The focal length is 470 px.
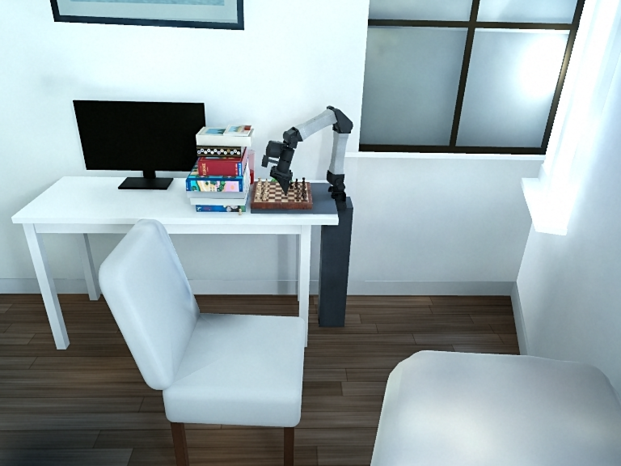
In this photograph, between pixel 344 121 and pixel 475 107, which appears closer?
pixel 344 121

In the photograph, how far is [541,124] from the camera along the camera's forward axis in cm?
244.8

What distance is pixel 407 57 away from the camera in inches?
89.69

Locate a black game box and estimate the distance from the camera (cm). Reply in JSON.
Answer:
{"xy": [234, 152], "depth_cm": 206.1}

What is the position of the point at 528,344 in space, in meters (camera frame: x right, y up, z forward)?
(1.087, -0.554, 2.319)

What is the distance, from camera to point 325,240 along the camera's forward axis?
2308mm

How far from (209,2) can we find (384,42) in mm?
836

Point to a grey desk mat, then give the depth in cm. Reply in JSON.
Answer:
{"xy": [318, 189], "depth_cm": 236.2}

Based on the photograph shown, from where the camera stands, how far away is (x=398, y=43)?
2.249 m

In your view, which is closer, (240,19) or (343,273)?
(240,19)

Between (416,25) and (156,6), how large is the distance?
3.941 ft

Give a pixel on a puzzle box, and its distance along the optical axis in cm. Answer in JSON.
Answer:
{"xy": [210, 183], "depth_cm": 198.9}

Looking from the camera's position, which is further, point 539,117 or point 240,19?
point 539,117

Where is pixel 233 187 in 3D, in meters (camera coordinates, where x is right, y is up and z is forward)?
(-0.332, 0.197, 2.001)

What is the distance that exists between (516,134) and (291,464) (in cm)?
195.4

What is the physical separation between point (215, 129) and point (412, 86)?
3.309 ft

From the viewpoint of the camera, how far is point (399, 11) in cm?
218.8

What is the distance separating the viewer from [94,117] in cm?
225.2

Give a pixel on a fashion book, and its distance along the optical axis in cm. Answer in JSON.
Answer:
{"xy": [212, 201], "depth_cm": 206.5}

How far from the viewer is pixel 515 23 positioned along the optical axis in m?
2.213

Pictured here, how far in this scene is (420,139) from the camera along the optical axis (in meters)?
2.463
